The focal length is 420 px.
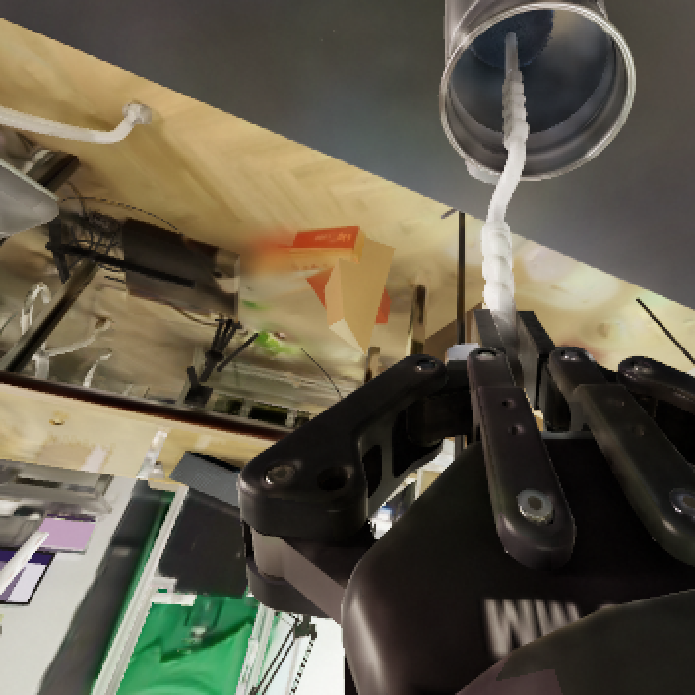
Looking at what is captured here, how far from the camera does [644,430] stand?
0.079 meters

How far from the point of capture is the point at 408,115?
0.398 meters

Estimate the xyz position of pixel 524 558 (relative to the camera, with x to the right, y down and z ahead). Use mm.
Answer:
(29, 30, 66)

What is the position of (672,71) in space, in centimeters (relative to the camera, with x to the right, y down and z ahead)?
(30.3, -25.4, 28.1)

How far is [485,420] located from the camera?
8.9 centimetres

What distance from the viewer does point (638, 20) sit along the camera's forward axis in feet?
0.838

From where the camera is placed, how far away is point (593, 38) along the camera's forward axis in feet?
0.583

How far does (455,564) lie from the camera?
0.070 meters

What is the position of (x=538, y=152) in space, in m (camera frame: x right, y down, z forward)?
(0.103, -0.103, 0.186)

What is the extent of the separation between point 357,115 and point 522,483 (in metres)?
0.439

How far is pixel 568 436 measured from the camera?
0.091 m

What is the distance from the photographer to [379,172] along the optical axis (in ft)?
1.564

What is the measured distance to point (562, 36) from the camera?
0.735 ft
